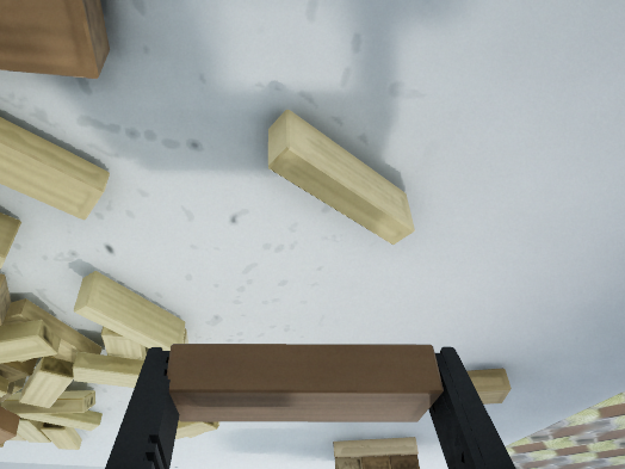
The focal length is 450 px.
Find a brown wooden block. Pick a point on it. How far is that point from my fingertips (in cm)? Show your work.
Where the fingertips would meet: pixel (300, 369), depth ≈ 12.1 cm
Brown wooden block: pixel (218, 390), depth ≈ 10.7 cm
Forward = object depth − fingertip depth = 10.7 − 12.1 = -1.4 cm
Right of the fingertips ≈ -2.0 cm
Down from the fingertips ≈ 0.2 cm
Straight-line distance = √(forward² + right² + down²) = √((-1.4)² + (-2.0)² + 0.2²) = 2.4 cm
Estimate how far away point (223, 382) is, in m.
0.108
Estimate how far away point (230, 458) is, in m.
0.422
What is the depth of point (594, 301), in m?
0.202
